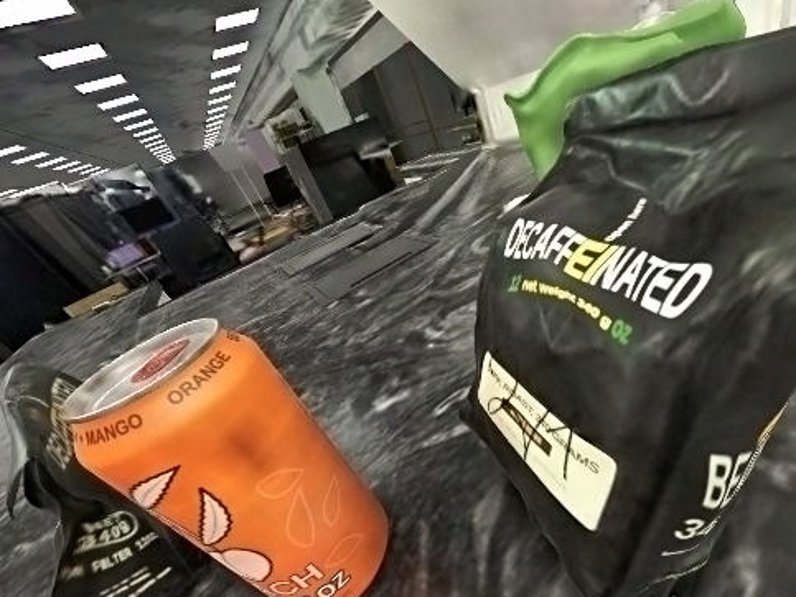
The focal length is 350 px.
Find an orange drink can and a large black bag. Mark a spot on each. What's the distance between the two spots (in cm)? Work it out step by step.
Orange drink can: pixel (145, 437), depth ≈ 11.2 cm
Large black bag: pixel (661, 406), depth ≈ 10.3 cm
Difference in the image plane ≈ 15.8 cm
Depth difference = 11.2 − 10.3 = 0.9 cm
Total distance = √(difference in the image plane² + depth difference²) = √(15.8² + 0.9²) = 15.8 cm
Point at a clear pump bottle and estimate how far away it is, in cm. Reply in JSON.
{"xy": [653, 10], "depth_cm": 53.2}
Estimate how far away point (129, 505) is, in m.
0.205
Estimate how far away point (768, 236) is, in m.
0.092
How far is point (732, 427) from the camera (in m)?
0.107
